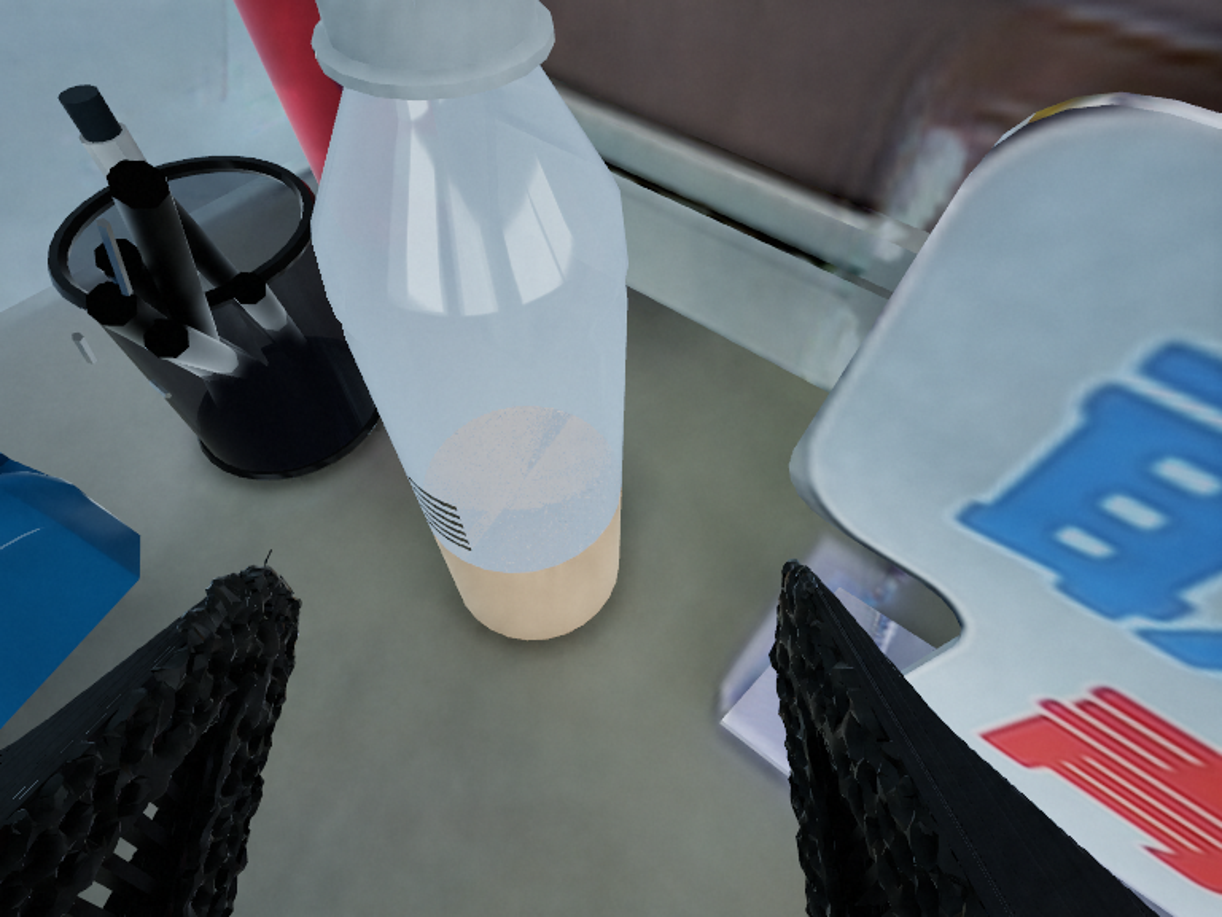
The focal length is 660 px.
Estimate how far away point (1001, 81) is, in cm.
14.3
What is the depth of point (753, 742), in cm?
22.7
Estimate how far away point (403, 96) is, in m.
0.096
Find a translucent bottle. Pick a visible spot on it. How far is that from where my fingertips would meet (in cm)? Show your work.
Where the fingertips would meet: pixel (530, 589), depth ≈ 10.6 cm
Translucent bottle: pixel (522, 320), depth ≈ 11.9 cm
Forward = object depth - fingertip depth = 11.9 - 10.6 = 1.3 cm
Right of the fingertips ≈ -0.3 cm
Down from the fingertips ≈ -4.6 cm
Straight-line distance = √(forward² + right² + down²) = √(1.3² + (-0.3)² + (-4.6)²) = 4.8 cm
